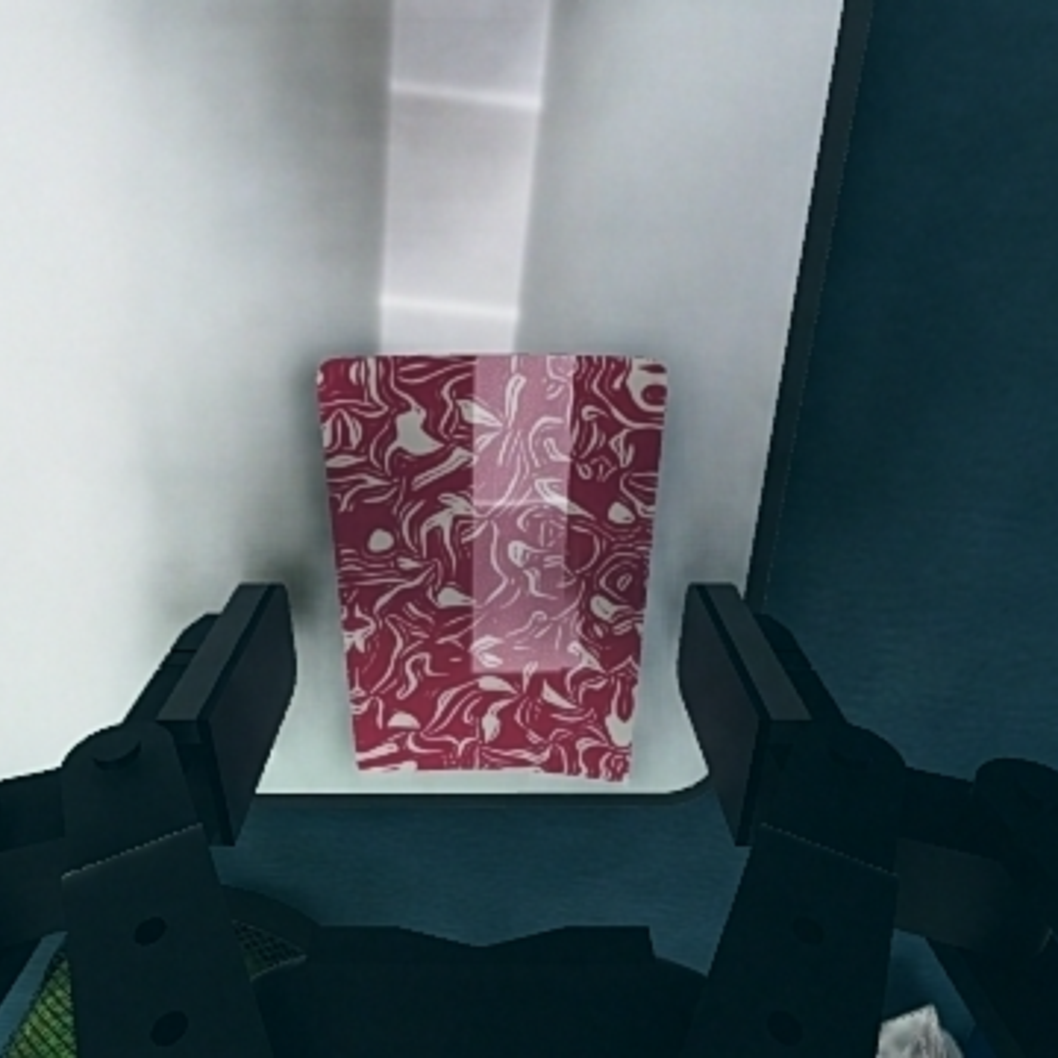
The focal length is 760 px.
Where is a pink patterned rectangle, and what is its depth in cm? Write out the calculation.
Position in the image: (556, 509)
Edges: (338, 568), (649, 568)
Apparent size = 649 - 338 = 311 px
Real size ≈ 5.6 cm
Depth = focal length * real size / apparent size = 760 * 5.6 / 311 = 13.7 cm
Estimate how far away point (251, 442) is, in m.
0.13
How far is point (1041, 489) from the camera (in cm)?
14.1
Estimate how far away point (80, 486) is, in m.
0.13
